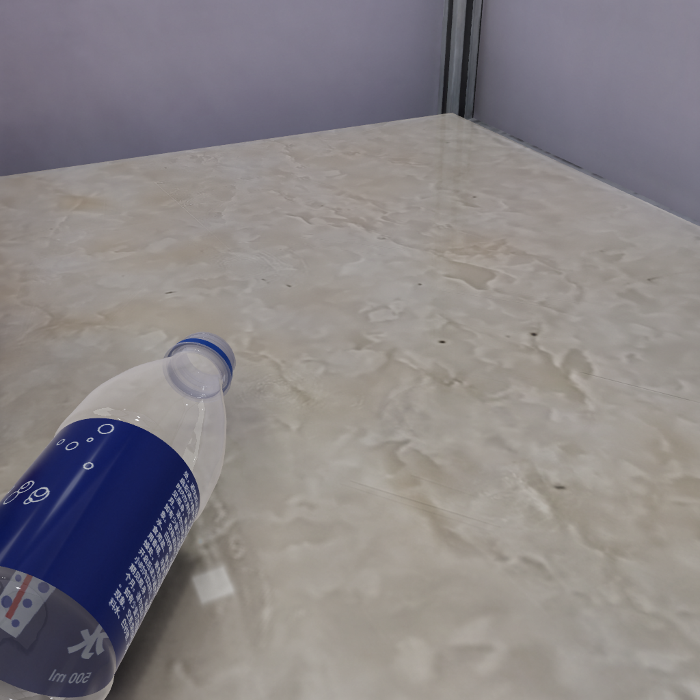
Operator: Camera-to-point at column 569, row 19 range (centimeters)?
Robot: around 68.0 centimetres
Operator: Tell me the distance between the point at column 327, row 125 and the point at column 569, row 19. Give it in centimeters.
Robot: around 26.1 centimetres
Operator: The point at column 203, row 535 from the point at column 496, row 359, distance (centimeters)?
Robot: around 18.4 centimetres
